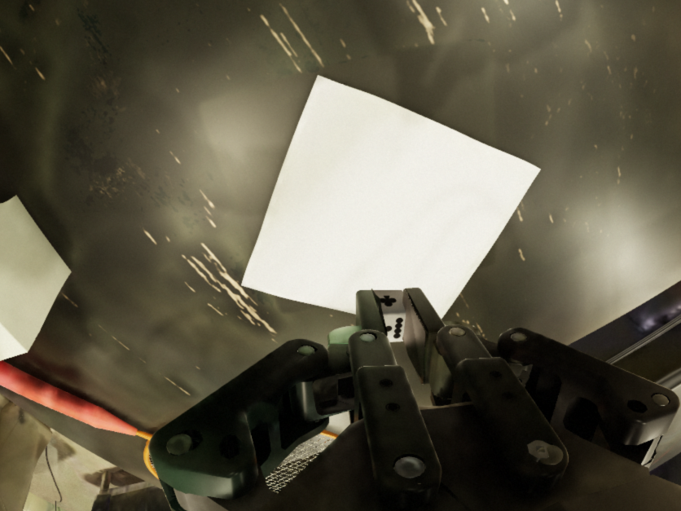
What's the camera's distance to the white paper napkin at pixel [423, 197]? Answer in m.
Roughly 0.28 metres.

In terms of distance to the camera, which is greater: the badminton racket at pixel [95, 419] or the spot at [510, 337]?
It's the badminton racket at pixel [95, 419].

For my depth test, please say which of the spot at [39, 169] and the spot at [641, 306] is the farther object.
The farther one is the spot at [641, 306].

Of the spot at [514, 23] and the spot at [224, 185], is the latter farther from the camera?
yes

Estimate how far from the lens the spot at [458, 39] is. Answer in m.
Depth: 0.22 metres.

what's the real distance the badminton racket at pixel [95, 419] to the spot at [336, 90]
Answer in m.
Around 0.41 metres.

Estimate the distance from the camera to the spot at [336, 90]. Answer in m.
About 0.23 metres.

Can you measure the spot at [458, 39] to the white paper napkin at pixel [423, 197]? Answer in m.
roughly 0.11 metres

